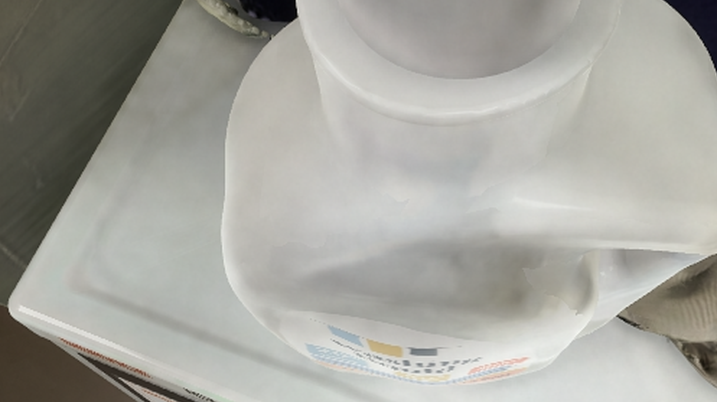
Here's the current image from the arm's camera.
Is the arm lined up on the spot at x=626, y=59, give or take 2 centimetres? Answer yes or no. No.
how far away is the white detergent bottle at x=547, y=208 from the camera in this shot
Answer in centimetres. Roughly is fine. 13 centimetres.
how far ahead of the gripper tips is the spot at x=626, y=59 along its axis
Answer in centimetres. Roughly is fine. 9 centimetres.
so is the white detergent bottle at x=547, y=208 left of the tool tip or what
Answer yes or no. No.
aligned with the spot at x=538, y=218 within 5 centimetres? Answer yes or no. Yes.
